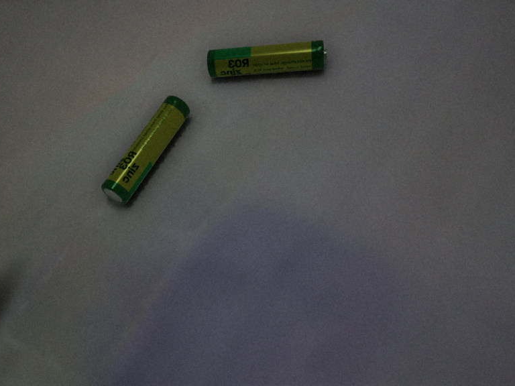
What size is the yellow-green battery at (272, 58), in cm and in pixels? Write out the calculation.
Real size ≈ 4.3 cm
Opposite edges: (207, 63), (327, 54)
Apparent size = √((327 − 207)² + (63 − 54)²) = 120 px
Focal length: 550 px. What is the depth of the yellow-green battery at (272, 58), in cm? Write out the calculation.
Depth = focal length × real size ÷ apparent size = 550 × 4.3 ÷ 120 = 19.7 cm
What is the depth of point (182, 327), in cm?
15.9
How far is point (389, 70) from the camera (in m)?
0.194
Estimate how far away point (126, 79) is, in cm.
22.0
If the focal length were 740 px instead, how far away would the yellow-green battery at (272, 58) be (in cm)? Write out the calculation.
Depth = focal length × real size ÷ apparent size = 740 × 4.3 ÷ 120 = 26.5 cm
